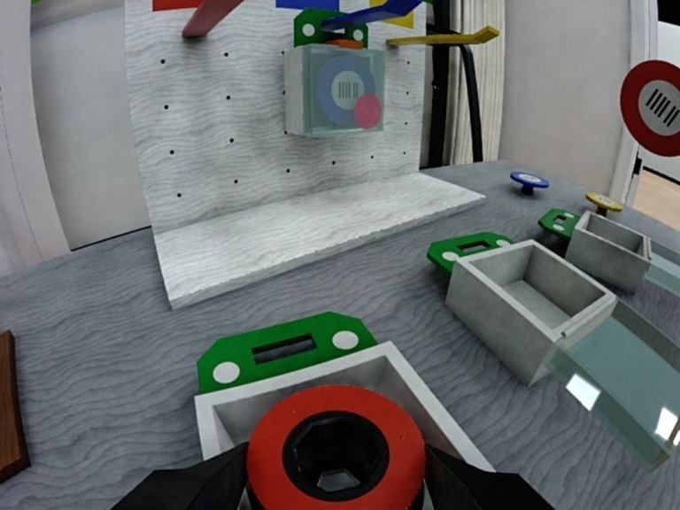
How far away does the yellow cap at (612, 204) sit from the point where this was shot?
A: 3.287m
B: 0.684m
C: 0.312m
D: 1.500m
C
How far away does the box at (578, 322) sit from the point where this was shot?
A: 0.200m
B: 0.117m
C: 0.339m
B
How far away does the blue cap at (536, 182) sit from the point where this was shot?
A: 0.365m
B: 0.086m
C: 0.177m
A
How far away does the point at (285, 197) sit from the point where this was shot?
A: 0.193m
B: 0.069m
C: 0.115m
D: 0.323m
D
